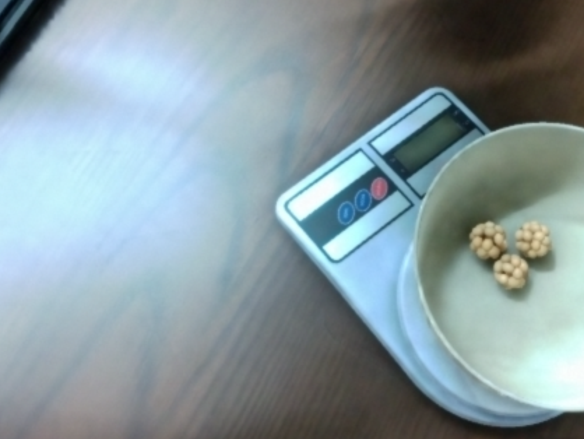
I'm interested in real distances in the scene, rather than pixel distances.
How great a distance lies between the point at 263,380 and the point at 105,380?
9.7 centimetres

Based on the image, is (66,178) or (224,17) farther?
(224,17)

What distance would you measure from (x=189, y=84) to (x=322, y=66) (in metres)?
0.095

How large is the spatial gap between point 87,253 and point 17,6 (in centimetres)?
18.3

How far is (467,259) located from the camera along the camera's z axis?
1.817 ft

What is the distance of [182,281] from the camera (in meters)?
0.586

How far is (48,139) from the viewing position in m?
0.615

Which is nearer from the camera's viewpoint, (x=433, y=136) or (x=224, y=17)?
(x=433, y=136)

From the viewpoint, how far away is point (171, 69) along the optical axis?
63.5 cm

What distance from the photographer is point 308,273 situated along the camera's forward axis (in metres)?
0.591

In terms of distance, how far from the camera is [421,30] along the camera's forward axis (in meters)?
0.653

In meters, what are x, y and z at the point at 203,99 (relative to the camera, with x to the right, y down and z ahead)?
(-0.061, -0.083, 0.628)

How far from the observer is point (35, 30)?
25.22 inches

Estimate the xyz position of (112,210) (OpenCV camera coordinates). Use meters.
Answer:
(-0.117, -0.006, 0.600)

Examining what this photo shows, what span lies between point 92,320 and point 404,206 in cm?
21.1

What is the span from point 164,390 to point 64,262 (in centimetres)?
10.6

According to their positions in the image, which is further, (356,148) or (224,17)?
(224,17)

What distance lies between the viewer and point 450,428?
56.1 centimetres

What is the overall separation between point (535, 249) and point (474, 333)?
64 millimetres

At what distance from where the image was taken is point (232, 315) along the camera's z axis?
580 mm

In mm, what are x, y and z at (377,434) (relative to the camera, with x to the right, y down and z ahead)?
(54, 134, 559)
